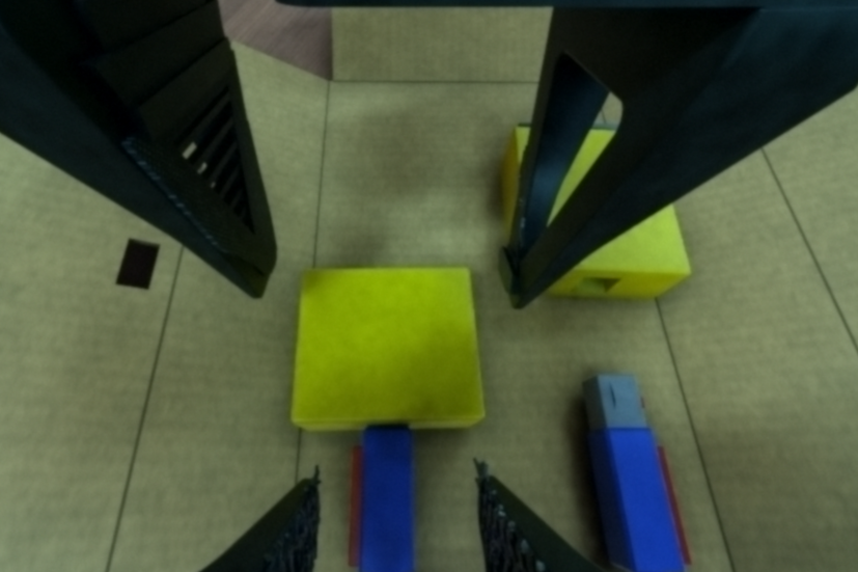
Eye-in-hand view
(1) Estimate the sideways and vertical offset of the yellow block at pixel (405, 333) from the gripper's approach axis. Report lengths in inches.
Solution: To center the yellow block at pixel (405, 333) on the tool axis, the gripper moves 0.1 in to the right and 1.0 in up.
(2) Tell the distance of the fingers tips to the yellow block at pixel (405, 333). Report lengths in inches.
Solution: The gap is 2.1 in.
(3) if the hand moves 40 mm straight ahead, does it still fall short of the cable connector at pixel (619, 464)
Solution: no
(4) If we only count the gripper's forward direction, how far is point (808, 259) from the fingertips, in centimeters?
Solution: Estimated 7.1 cm.
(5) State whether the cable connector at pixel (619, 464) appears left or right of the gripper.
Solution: I'm going with right.
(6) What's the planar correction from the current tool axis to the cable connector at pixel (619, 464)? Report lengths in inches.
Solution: You'd move 2.8 in to the right and 0.4 in down.
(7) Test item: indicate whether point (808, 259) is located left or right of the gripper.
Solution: The answer is right.
